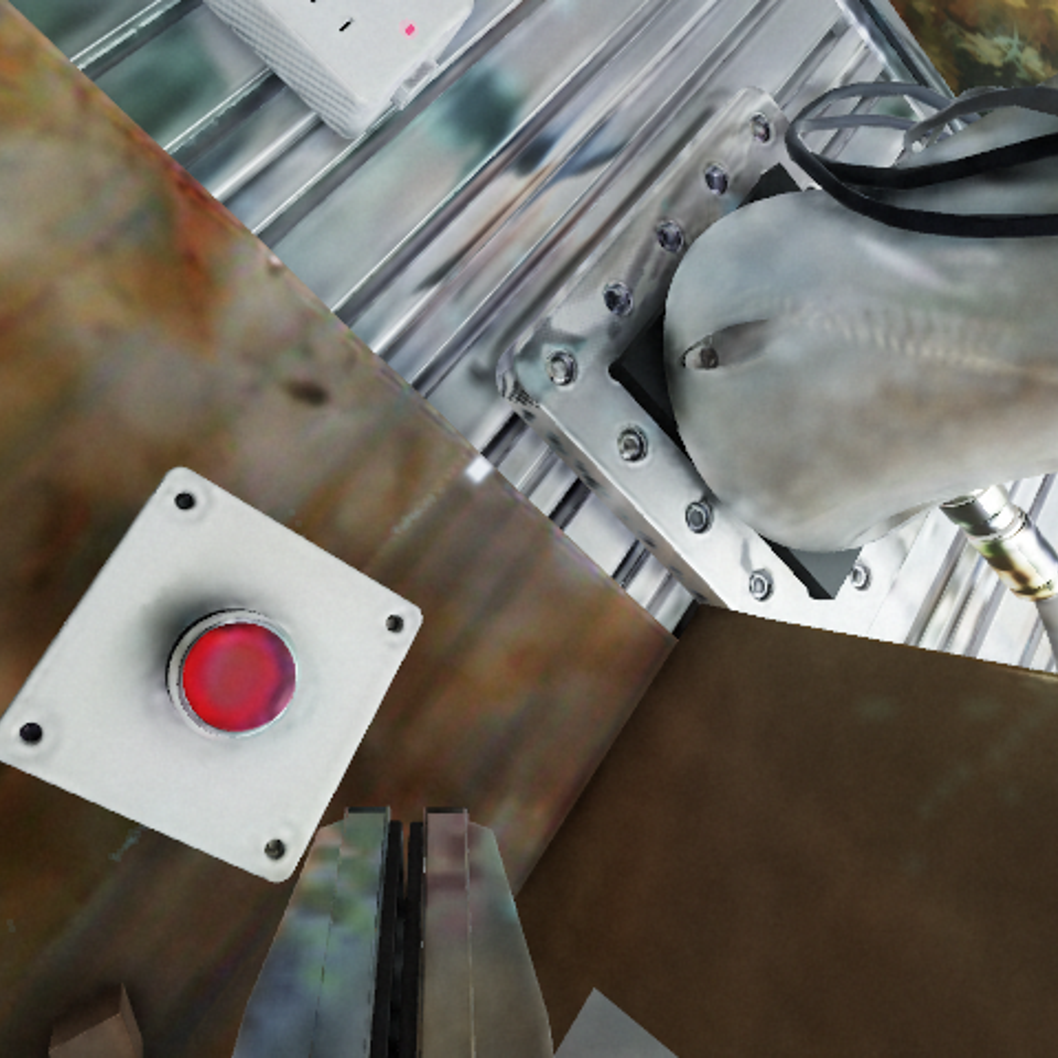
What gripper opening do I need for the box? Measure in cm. 7.2
